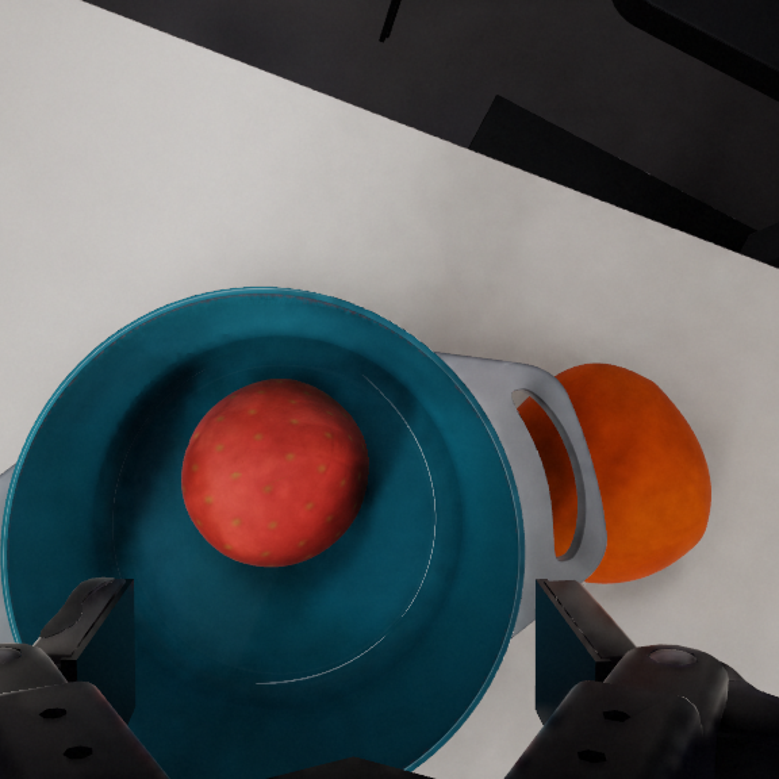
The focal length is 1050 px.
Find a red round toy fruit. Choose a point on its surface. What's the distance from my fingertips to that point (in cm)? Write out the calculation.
Where the fingertips would meet: at (333, 626), depth ≈ 17.2 cm
Red round toy fruit: at (298, 448), depth ≈ 25.5 cm
Forward = object depth − fingertip depth = 25.5 − 17.2 = 8.3 cm
Right of the fingertips ≈ -0.8 cm
Down from the fingertips ≈ -2.5 cm
Total distance = √(forward² + right² + down²) = √(8.3² + (-0.8)² + (-2.5)²) = 8.7 cm
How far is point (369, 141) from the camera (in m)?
0.310
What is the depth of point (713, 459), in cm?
30.7
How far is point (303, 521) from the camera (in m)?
0.260
